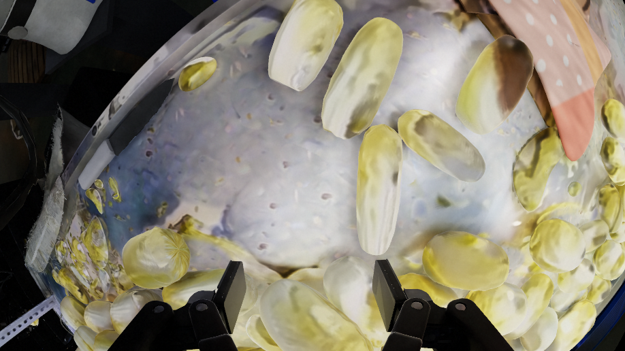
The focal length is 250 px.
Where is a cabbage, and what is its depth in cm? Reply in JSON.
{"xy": [371, 175], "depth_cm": 21.1}
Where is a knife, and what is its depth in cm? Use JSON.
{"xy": [110, 147], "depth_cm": 25.1}
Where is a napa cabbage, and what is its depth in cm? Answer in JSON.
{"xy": [553, 235], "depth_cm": 19.9}
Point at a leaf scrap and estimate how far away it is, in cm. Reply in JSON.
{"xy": [197, 71], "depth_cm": 23.2}
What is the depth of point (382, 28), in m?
0.185
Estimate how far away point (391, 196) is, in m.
0.213
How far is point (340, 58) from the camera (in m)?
0.231
